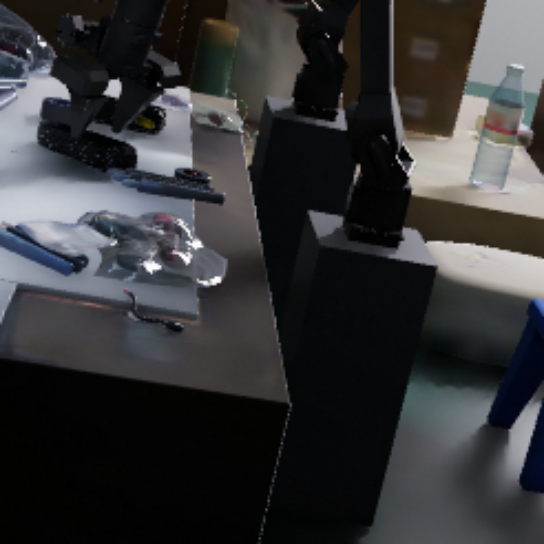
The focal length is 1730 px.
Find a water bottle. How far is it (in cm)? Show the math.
Pixel: (509, 118)
Opposite edges: (485, 189), (517, 64)
Span in pixels = √((517 - 485)² + (189 - 64)²) = 129 px
Actual span ≈ 22.9 cm
Depth = focal length · actual span / span in pixels = 1730 · 22.9 / 129 = 307.1 cm
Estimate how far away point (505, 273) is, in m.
2.781
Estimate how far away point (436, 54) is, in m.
3.384
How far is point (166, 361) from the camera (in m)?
1.548
